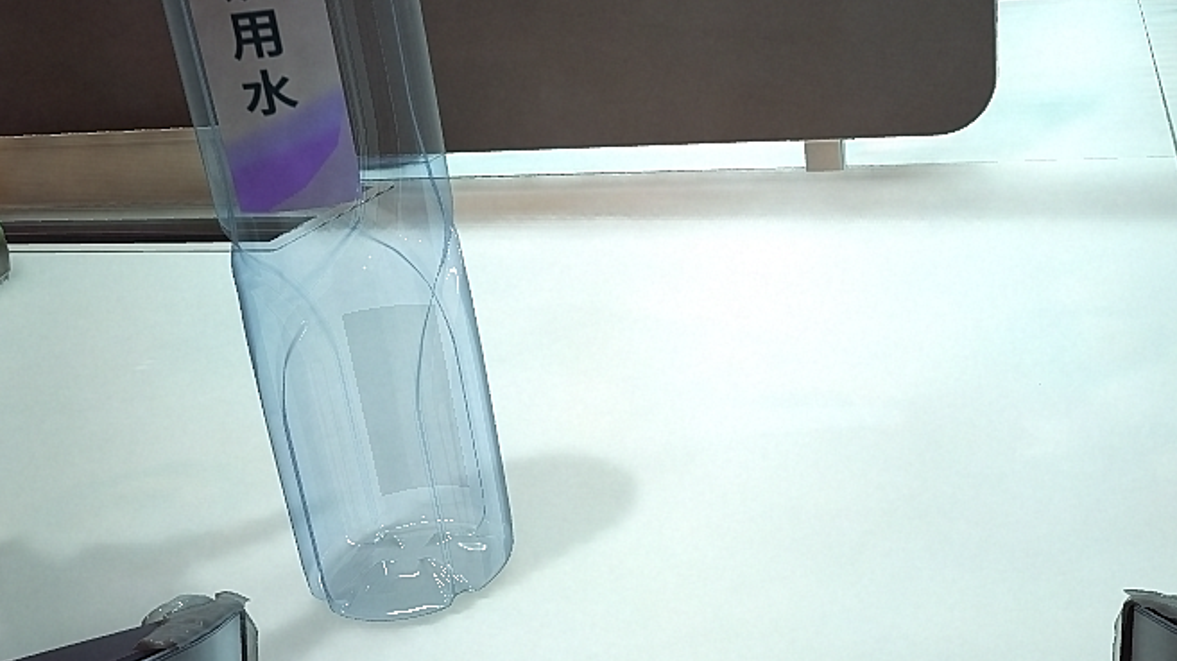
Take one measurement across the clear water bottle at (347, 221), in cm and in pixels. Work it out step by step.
Real span ≈ 5.8 cm
Endpoints: (231, 251), (453, 195)
Span in the image = sqrt((453 - 231)^2 + (251 - 195)^2) = 229 px
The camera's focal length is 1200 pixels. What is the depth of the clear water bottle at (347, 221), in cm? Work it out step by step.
Depth = focal length * real span / span in the image = 1200 * 5.8 / 229 = 30.4 cm
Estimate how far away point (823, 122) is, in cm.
72.9
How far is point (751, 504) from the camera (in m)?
0.37
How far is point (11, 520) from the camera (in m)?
0.42
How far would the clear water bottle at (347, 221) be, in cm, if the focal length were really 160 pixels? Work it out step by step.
Depth = focal length * real span / span in the image = 160 * 5.8 / 229 = 4.1 cm
